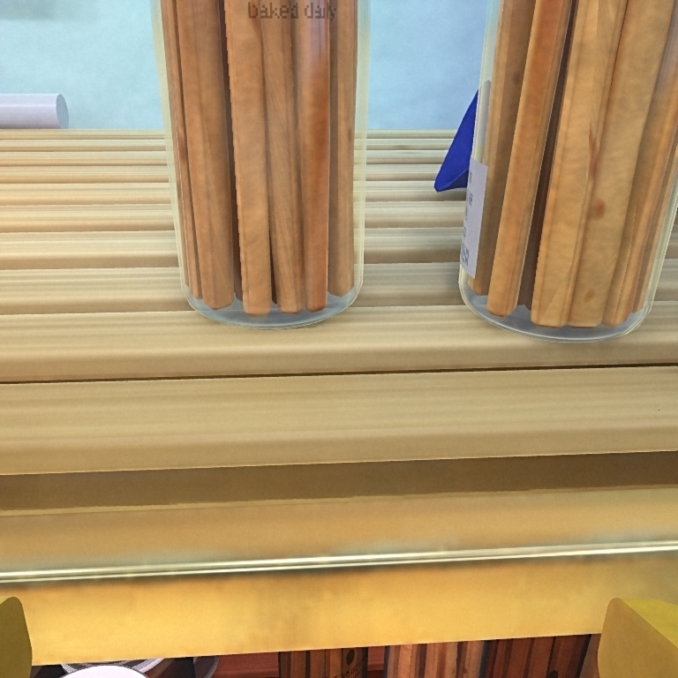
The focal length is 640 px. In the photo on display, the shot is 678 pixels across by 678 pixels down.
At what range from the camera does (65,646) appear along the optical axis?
0.13 metres

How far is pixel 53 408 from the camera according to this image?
0.14 m

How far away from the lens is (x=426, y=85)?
484 millimetres

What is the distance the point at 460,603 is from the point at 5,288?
0.522 ft

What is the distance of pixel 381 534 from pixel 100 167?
281 millimetres

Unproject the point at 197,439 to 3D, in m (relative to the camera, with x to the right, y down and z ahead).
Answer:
(-0.029, 0.021, 0.132)

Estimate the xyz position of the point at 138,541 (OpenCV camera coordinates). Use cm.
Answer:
(-4.1, 4.1, 13.0)

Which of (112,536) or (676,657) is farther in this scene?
(112,536)

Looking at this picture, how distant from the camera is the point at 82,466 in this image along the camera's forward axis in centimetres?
13.2

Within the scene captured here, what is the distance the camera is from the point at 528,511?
13.8 cm

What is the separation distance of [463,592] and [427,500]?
20mm

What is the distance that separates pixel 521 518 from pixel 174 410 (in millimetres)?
78

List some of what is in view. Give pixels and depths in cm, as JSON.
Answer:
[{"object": "breadstick container", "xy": [262, 208], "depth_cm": 15.3}]

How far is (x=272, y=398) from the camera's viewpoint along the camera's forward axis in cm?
14.4

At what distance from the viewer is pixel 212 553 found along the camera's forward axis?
0.416ft

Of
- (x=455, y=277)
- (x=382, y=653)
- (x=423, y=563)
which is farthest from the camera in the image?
(x=382, y=653)

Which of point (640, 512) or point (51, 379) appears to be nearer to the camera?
point (640, 512)

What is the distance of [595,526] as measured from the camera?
135 mm
